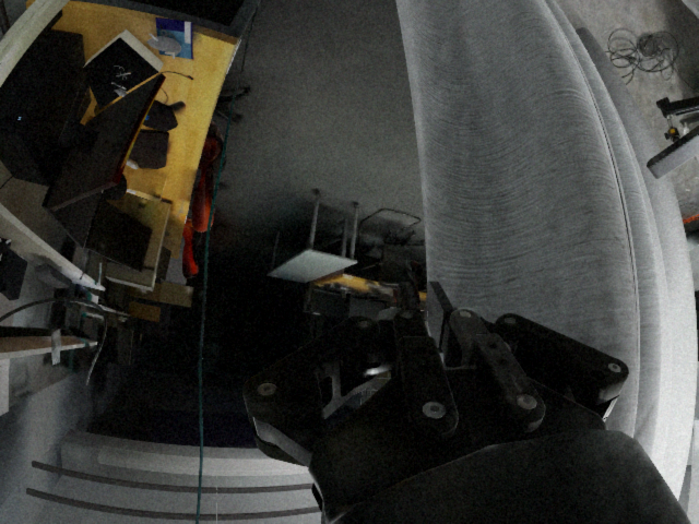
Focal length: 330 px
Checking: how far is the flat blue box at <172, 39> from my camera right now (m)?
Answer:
Close to 0.81 m.
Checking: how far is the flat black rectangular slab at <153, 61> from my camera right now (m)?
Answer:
Close to 0.88 m.
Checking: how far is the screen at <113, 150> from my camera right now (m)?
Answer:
Close to 0.69 m.
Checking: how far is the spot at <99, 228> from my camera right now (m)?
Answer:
Close to 1.49 m.
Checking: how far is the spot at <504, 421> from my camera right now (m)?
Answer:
Close to 0.07 m.
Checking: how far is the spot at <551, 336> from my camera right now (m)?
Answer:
Close to 0.10 m.
